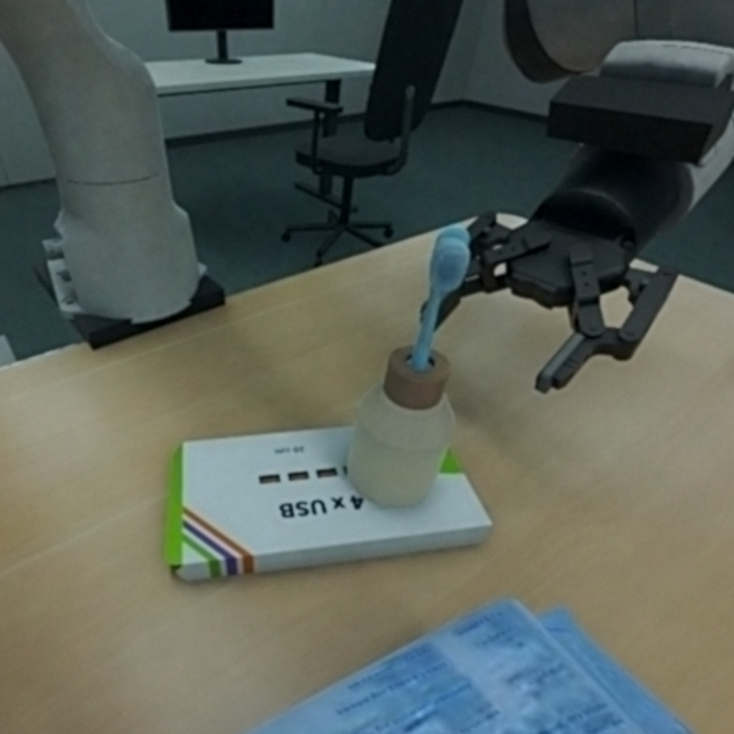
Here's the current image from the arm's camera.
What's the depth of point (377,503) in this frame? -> 12.8 inches
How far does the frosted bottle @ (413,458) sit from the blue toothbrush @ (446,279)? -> 4.6 inches
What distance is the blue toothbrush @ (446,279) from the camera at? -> 9.2 inches
